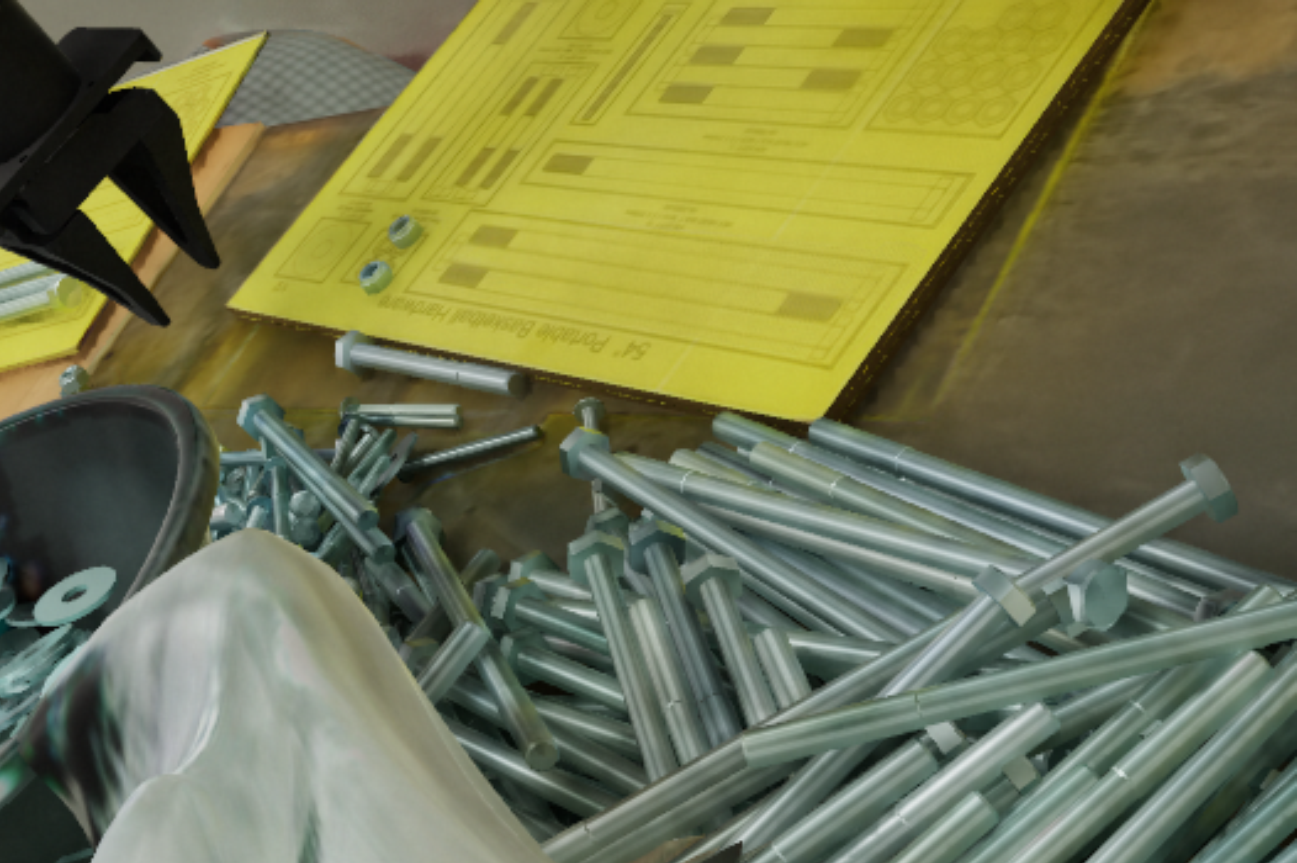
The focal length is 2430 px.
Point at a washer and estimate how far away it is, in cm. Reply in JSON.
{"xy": [57, 605], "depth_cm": 79.4}
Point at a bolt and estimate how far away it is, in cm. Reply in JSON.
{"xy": [713, 703], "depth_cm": 65.1}
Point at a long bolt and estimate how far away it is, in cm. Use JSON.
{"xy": [851, 447], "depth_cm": 74.2}
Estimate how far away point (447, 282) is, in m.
0.967
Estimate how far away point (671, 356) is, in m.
0.840
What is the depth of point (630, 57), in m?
1.000
